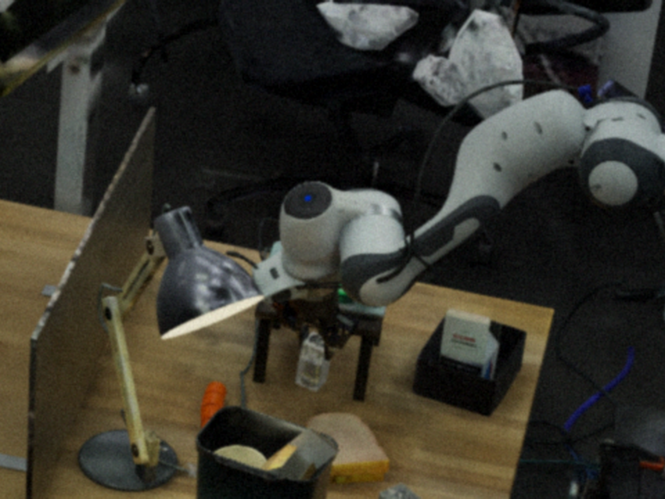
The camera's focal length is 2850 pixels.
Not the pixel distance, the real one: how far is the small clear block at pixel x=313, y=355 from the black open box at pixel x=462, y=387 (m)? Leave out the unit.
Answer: 0.27
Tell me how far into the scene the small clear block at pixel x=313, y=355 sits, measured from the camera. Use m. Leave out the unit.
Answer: 4.35
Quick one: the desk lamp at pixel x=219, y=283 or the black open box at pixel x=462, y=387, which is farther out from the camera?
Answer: black open box
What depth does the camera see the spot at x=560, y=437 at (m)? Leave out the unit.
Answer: 5.72
